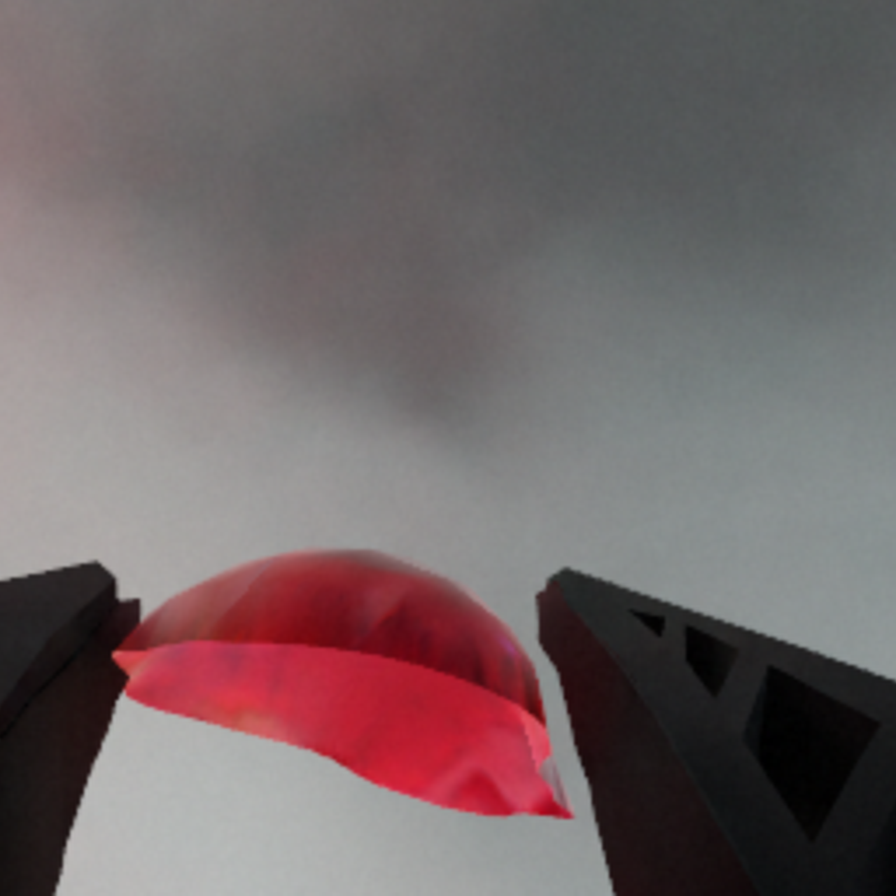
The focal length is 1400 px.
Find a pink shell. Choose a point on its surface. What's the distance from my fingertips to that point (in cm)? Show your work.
Where the fingertips would meet: pixel (335, 614), depth ≈ 12.8 cm
Pink shell: pixel (285, 649), depth ≈ 13.0 cm
Ahead = object depth − fingertip depth = 13.0 − 12.8 = 0.2 cm
Right of the fingertips ≈ -0.5 cm
Down from the fingertips ≈ 0.4 cm
Straight-line distance = √(ahead² + right² + down²) = √(0.2² + (-0.5)² + 0.4²) = 0.7 cm
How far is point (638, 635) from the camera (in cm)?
10.8
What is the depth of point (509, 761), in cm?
12.8
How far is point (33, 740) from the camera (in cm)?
9.5
